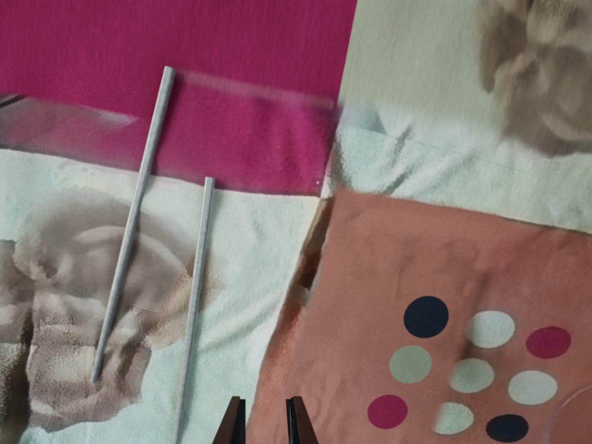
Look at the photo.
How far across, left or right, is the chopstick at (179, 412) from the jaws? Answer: 2.9 inches left to line up with the chopstick at (179, 412).
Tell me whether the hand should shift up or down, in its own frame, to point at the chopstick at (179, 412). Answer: In the gripper's own frame, the vertical direction toward the chopstick at (179, 412) is down.
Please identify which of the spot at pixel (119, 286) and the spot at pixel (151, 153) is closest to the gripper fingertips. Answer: The spot at pixel (119, 286) is the closer one.
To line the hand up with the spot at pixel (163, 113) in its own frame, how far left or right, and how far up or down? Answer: The in-plane displacement from the gripper axis to the spot at pixel (163, 113) amounts to 2.8 inches left and 7.3 inches up.
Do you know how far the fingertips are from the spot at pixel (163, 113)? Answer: The fingertips are 8.0 inches from the spot at pixel (163, 113).
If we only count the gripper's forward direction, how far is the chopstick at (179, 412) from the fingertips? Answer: It's 3.5 inches.
